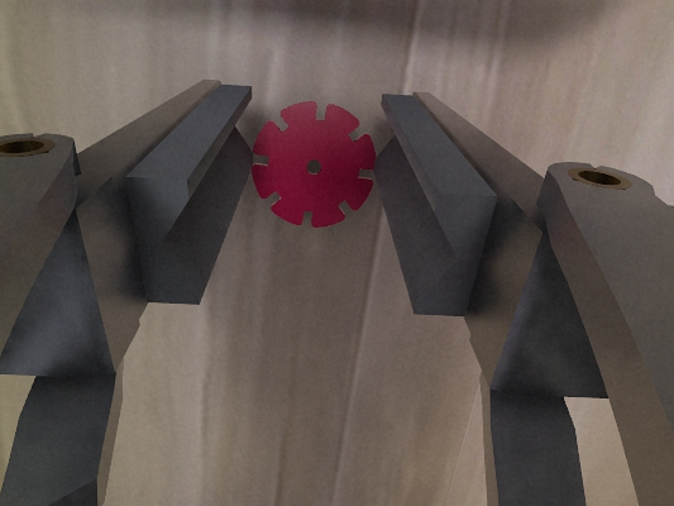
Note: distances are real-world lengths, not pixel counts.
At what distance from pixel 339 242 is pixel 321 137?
0.052m

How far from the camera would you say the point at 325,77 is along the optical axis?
0.142 meters

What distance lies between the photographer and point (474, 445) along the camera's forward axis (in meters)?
0.191

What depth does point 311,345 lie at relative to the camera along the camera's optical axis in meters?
0.172

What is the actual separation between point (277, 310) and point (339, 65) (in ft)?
0.285

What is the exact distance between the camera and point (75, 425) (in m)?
0.048

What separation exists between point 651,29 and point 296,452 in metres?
0.195

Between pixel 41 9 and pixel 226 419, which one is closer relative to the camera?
pixel 41 9

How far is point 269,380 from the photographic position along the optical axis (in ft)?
0.578

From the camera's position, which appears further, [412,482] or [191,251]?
[412,482]

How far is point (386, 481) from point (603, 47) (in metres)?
0.181

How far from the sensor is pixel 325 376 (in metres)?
0.177

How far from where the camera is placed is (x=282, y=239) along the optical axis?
15.8 centimetres

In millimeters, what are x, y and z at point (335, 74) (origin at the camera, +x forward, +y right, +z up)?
(141, -1, 56)

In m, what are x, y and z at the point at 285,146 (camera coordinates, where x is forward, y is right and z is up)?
(0.115, -0.013, 0.027)

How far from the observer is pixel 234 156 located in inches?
4.01

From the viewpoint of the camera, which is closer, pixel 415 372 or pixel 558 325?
pixel 558 325
